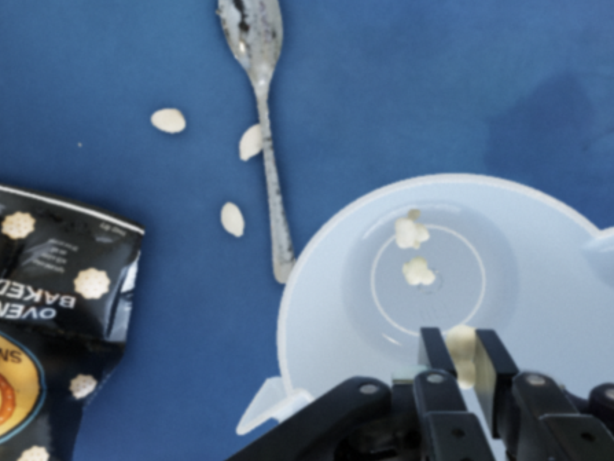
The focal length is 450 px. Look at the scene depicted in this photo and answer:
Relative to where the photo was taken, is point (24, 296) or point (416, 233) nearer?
point (416, 233)

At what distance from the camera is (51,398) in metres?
0.254

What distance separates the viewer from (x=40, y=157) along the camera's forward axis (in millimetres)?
298

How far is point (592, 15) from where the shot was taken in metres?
0.240

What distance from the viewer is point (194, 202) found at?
11.30 inches

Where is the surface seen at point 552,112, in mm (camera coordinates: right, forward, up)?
(142, 248, 67)

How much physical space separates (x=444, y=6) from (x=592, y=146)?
116mm

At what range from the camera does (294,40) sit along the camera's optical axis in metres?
0.267

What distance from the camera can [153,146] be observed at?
28.6cm

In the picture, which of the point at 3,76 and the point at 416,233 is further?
the point at 3,76

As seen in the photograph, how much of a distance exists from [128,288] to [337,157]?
14.9 centimetres

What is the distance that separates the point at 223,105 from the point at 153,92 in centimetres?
4.1

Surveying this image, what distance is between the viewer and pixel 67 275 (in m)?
0.276

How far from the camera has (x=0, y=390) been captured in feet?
0.793

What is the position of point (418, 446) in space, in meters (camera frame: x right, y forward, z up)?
(0.029, 0.111, -0.056)

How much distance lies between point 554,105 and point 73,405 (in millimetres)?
321

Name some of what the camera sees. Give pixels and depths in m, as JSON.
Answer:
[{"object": "black snack bag", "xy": [14, 431], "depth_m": 0.239}, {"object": "silver spoon", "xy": [253, 24], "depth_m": 0.266}]
